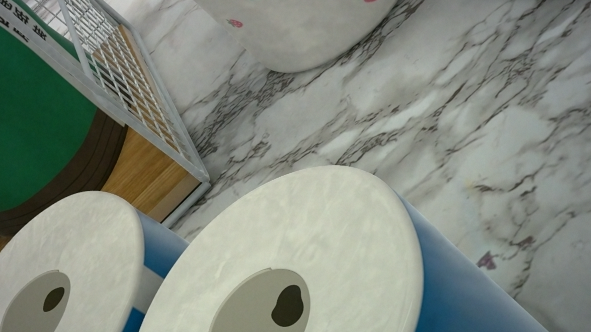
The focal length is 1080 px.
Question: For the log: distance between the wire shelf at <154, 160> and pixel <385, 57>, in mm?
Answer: 142 mm

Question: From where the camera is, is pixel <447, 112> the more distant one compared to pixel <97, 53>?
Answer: no

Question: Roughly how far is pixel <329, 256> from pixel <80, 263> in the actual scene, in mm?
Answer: 125 mm

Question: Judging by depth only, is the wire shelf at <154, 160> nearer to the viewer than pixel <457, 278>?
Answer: no

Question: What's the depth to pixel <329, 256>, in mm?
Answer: 312 mm

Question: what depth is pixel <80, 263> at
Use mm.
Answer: 400 mm

